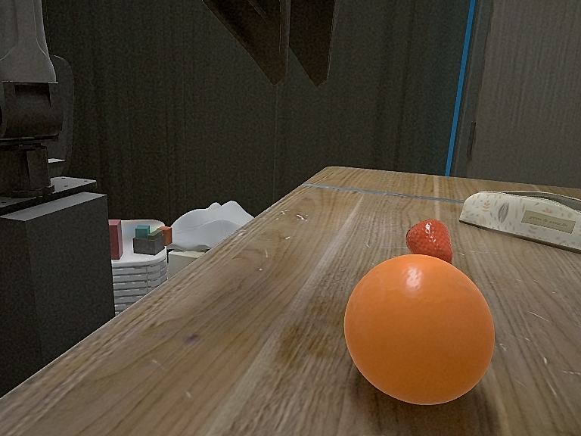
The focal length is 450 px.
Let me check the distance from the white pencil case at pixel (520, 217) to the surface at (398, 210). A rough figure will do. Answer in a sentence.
I get 15 centimetres.

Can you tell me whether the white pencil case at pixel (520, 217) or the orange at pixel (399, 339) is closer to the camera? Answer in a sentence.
The orange is nearer.

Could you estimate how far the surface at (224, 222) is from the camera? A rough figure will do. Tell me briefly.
Estimated at 155 centimetres.

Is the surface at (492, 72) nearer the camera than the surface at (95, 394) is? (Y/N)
N

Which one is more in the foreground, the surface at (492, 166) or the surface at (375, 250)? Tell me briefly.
The surface at (375, 250), by the look of it.

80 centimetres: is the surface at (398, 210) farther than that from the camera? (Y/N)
N

